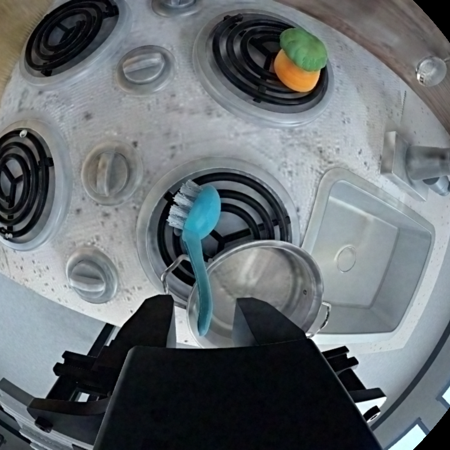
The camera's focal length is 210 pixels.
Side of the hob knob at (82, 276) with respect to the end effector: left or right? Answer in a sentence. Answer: To grasp the hob knob at (82, 276), the jaws have to slide left.
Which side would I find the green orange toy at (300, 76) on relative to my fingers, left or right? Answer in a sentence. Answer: To line up with the green orange toy at (300, 76), the gripper must shift right.
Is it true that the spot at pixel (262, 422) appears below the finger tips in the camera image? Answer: Yes.
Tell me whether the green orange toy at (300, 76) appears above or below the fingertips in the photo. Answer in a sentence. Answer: In the photo, the green orange toy at (300, 76) is above the fingertips.
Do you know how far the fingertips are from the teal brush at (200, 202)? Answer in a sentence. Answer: The teal brush at (200, 202) sits 5.6 centimeters from the gripper's fingertips.
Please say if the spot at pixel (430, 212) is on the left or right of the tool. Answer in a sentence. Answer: From the hand's current position, the spot at pixel (430, 212) is to the right.
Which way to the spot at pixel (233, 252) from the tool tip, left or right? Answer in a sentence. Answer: The lateral correction needed for the spot at pixel (233, 252) is to the right.
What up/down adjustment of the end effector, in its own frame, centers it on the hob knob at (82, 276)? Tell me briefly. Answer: It's 1.6 centimeters down in the gripper's frame.
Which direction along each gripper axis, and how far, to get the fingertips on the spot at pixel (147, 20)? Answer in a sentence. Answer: The gripper-frame move from the fingertips to the spot at pixel (147, 20) is 5.2 centimeters to the left, 23.0 centimeters up and 8.6 centimeters forward.
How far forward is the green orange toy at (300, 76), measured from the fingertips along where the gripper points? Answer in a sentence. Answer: The forward offset of the green orange toy at (300, 76) from the gripper's fingertips along the tool axis is 4.7 centimeters.
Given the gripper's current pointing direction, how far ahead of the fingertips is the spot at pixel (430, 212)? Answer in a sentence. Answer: The forward offset of the spot at pixel (430, 212) from the gripper's fingertips along the tool axis is 8.9 centimeters.
